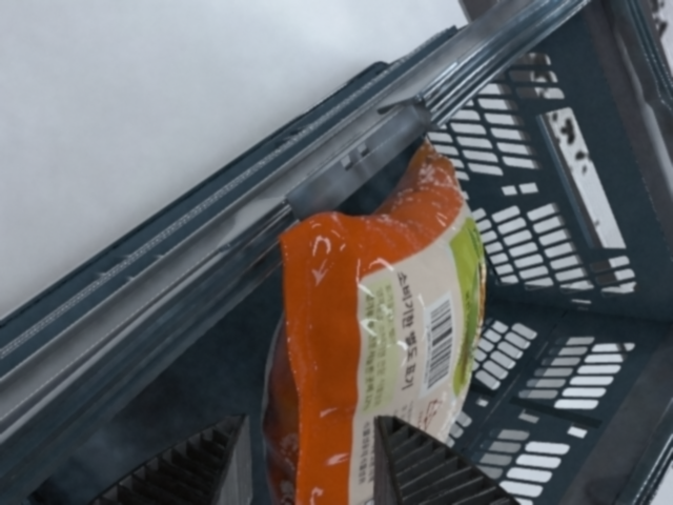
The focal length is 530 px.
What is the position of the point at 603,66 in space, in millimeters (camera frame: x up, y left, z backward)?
(81, -116, -233)

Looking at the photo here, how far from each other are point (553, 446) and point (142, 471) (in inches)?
16.62

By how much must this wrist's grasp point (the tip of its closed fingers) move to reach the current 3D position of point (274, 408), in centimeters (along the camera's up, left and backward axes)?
(0.4, 1.4, -3.2)

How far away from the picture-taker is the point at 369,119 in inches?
6.97

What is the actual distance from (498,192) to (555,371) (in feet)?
0.532

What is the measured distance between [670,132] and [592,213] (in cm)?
167.8

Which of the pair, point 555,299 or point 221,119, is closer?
point 221,119

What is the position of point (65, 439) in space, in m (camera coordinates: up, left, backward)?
(-0.038, 0.055, -0.108)

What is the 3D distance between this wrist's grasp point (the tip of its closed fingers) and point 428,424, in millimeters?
63

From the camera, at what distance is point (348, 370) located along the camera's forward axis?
15.3cm

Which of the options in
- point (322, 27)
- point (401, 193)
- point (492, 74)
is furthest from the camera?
point (322, 27)

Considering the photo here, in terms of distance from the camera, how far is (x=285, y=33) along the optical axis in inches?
12.30

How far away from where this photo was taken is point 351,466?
16.7 centimetres

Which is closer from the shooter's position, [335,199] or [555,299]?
[335,199]

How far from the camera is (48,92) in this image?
0.815ft

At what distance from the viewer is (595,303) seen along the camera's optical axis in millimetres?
323

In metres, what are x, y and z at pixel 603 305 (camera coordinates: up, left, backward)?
(-0.032, -0.159, -0.320)

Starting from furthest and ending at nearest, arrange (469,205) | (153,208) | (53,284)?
(469,205), (153,208), (53,284)

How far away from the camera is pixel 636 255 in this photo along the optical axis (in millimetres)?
282

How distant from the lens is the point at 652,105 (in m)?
0.223

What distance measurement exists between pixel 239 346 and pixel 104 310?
15.7 cm

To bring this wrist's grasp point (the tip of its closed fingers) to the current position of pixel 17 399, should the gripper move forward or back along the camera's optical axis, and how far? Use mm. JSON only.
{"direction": "back", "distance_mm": 22}

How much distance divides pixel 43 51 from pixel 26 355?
14.9cm

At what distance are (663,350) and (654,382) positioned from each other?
22mm

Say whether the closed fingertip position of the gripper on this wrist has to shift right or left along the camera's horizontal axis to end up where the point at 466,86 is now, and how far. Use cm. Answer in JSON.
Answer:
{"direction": "right", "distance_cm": 4.8}

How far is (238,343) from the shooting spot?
0.968 ft

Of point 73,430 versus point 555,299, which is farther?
point 555,299
